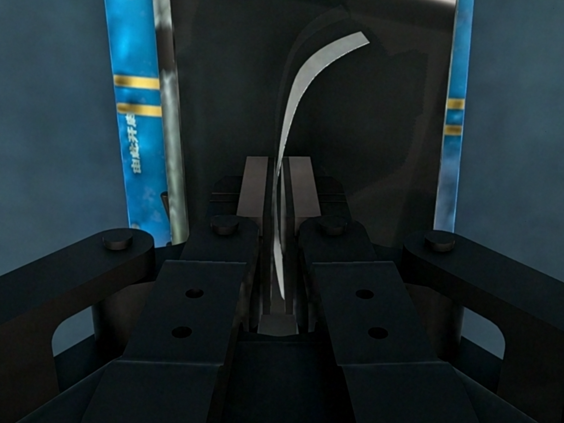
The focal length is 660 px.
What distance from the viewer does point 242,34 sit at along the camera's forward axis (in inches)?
6.40

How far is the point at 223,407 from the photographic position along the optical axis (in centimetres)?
7.8

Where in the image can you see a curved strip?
[329, 50]

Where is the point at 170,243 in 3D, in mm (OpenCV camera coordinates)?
(-32, 9, 191)

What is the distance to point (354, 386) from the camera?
0.225ft

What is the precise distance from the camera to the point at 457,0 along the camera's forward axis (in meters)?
0.159

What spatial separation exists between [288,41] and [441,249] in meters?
0.075

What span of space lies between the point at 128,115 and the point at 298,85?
0.055m

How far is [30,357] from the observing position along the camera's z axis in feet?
0.316

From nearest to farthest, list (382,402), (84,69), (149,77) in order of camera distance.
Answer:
1. (382,402)
2. (149,77)
3. (84,69)

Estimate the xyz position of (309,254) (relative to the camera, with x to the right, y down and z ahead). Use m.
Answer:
(0.005, 0.007, 0.110)

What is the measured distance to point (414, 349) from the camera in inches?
3.09

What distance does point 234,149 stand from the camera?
0.175 meters

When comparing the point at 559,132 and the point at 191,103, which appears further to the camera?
the point at 559,132

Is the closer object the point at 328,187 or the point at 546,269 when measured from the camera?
the point at 328,187

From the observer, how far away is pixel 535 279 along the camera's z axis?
0.340 ft

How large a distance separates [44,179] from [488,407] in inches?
7.64

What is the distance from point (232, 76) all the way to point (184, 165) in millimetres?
27
